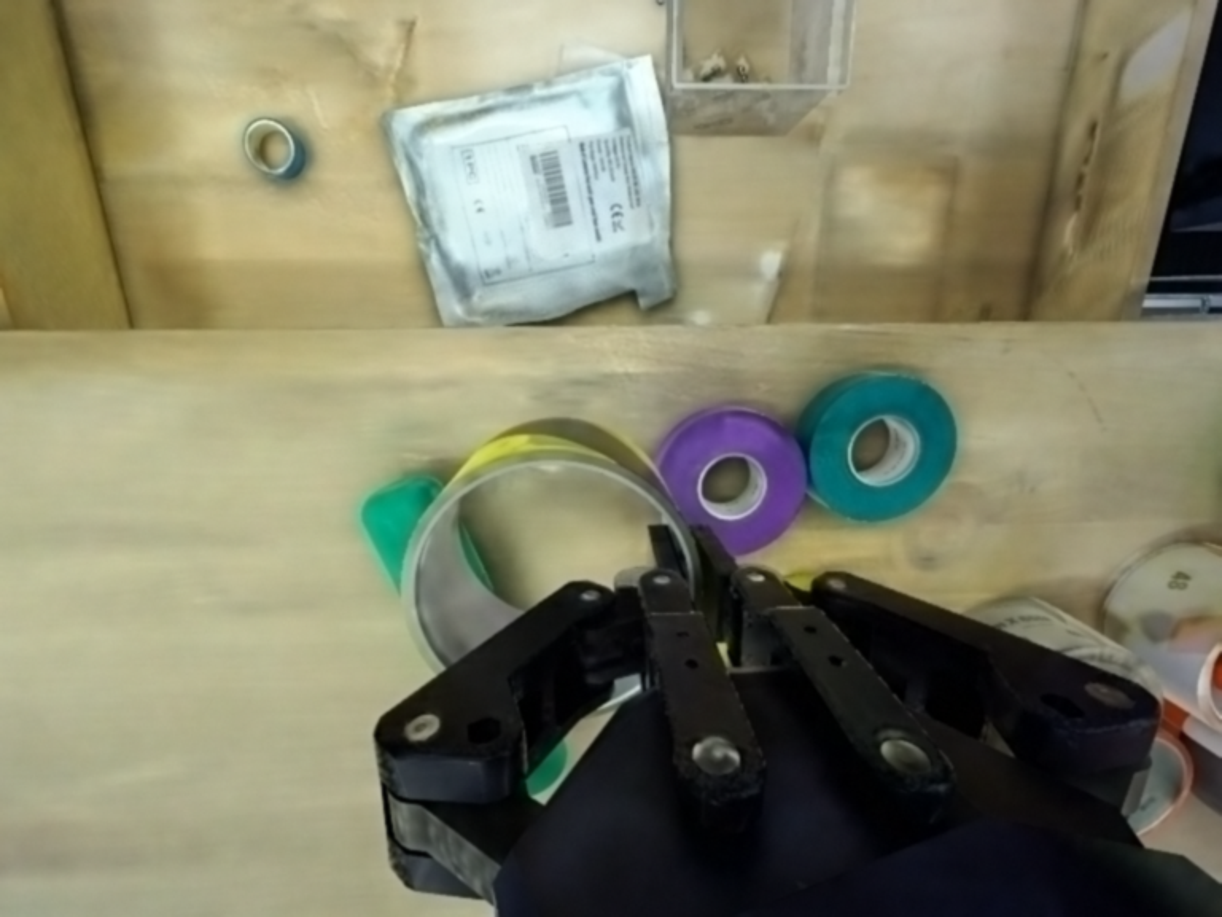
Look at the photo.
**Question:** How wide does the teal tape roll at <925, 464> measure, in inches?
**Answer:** In reality, the teal tape roll at <925, 464> is 2.9 inches wide.

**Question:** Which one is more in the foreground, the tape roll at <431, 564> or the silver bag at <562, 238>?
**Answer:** Between the tape roll at <431, 564> and the silver bag at <562, 238>, the one more in the foreground is the tape roll.

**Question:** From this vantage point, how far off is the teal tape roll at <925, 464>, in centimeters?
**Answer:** From the viewpoint of this photo, the teal tape roll at <925, 464> is 24.1 centimeters away.

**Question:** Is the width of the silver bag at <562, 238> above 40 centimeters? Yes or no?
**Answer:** No.

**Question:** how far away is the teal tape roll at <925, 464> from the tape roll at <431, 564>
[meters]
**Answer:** The distance separating the tape roll at <431, 564> and the teal tape roll at <925, 464> is roughly 0.227 meters.

